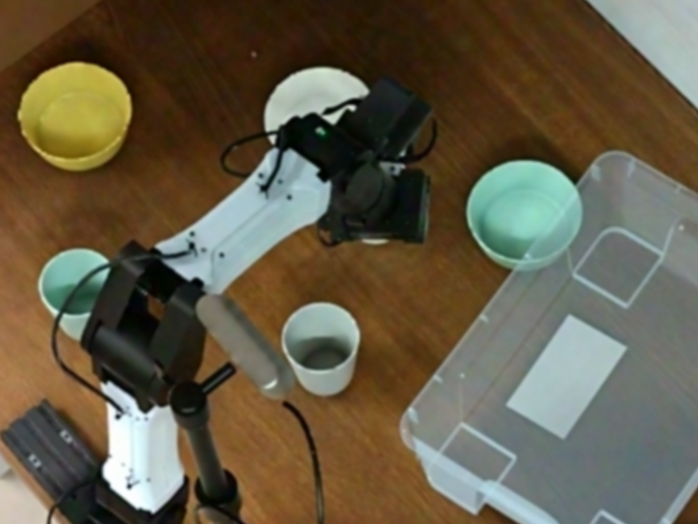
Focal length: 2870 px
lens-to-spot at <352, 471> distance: 2.91 meters
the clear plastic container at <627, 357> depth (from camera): 2.94 meters
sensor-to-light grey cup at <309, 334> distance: 2.94 meters
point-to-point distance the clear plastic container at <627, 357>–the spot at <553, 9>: 0.43 meters
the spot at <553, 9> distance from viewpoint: 3.14 meters
